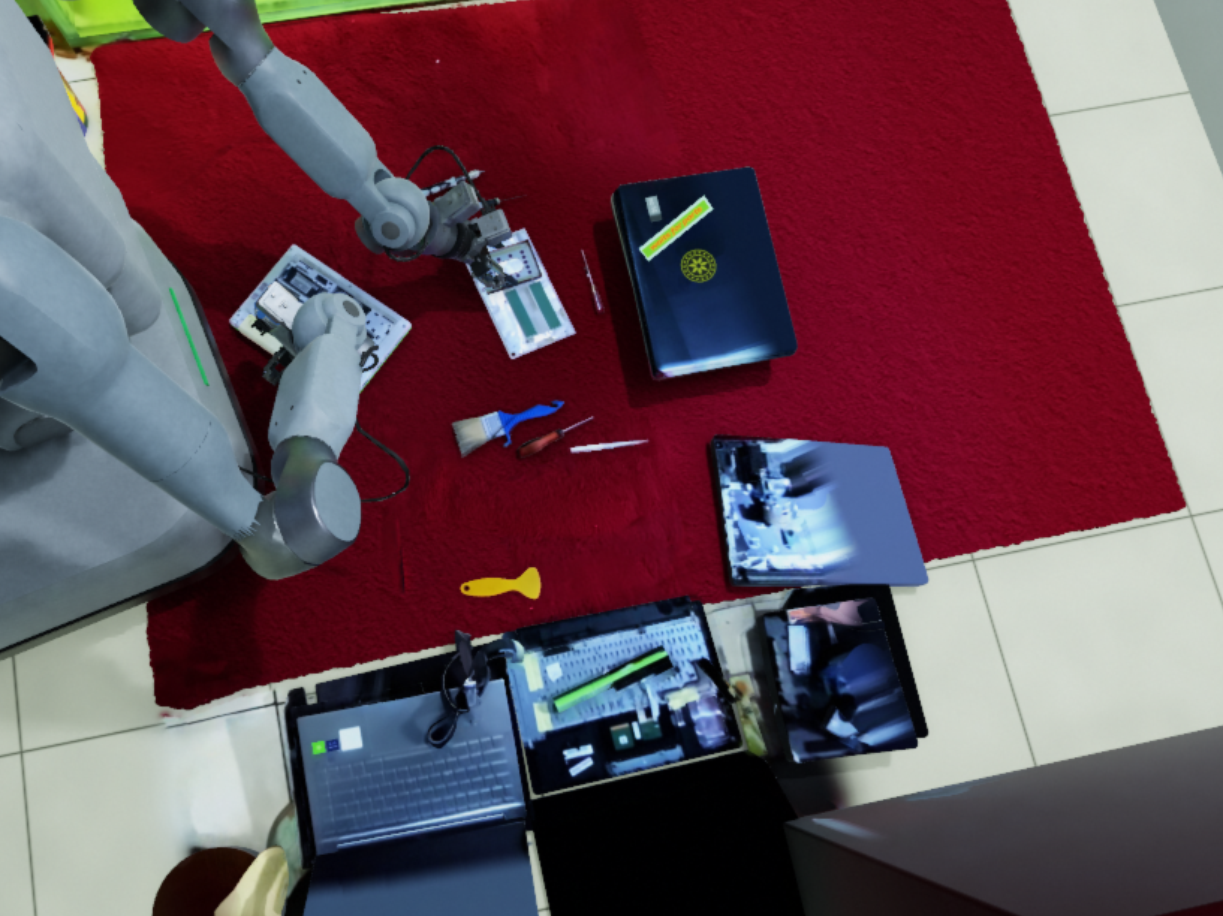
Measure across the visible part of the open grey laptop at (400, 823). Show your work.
Real span ≈ 31.6 cm
Opposite edges: (314, 840), (523, 800)
Apparent span = √((523 - 314)² + (840 - 800)²) = 213 px
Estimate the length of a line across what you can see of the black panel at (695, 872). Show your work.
Real span ≈ 37.7 cm
Opposite edges: (549, 906), (788, 851)
Apparent span = √((788 - 549)² + (906 - 851)²) = 245 px
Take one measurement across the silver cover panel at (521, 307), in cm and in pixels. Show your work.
Real span ≈ 12.2 cm
Opposite edges: (492, 321), (555, 291)
Apparent span = √((555 - 492)² + (321 - 291)²) = 70 px
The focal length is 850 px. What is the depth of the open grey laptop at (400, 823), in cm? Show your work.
Distance from the camera = focal length · real span / apparent span = 850 · 31.6 / 213 = 126.1 cm
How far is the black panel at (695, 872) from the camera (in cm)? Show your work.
Distance from the camera = focal length · real span / apparent span = 850 · 37.7 / 245 = 130.8 cm
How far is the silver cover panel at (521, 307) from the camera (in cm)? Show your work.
Distance from the camera = focal length · real span / apparent span = 850 · 12.2 / 70 = 148.1 cm
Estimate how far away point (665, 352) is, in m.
1.358
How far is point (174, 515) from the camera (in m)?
1.133
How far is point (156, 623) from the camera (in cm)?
135.9
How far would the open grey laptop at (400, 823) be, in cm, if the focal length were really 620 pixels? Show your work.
Distance from the camera = focal length · real span / apparent span = 620 · 31.6 / 213 = 92.0 cm
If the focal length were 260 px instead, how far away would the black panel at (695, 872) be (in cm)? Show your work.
Distance from the camera = focal length · real span / apparent span = 260 · 37.7 / 245 = 40.0 cm
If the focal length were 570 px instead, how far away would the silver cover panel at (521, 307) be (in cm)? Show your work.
Distance from the camera = focal length · real span / apparent span = 570 · 12.2 / 70 = 99.3 cm
